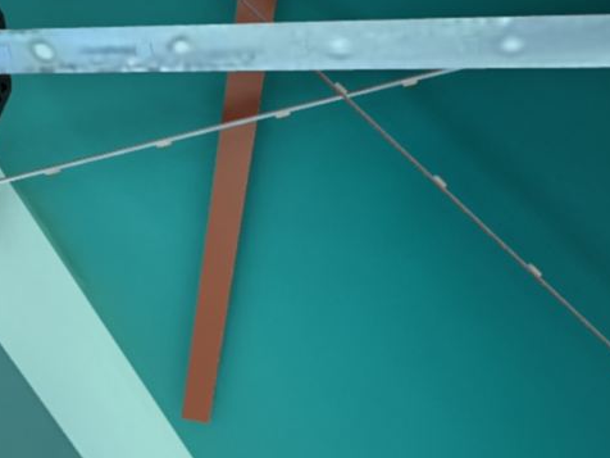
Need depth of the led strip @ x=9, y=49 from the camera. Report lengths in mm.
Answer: 181mm
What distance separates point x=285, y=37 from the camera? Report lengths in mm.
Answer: 166mm
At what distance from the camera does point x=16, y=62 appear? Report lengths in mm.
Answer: 183mm
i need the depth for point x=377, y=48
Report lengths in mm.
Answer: 163mm
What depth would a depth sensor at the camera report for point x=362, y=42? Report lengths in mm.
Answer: 163mm
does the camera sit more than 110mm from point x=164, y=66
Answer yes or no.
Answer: yes
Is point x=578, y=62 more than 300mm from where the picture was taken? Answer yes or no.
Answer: no
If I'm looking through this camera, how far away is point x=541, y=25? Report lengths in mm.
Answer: 154mm
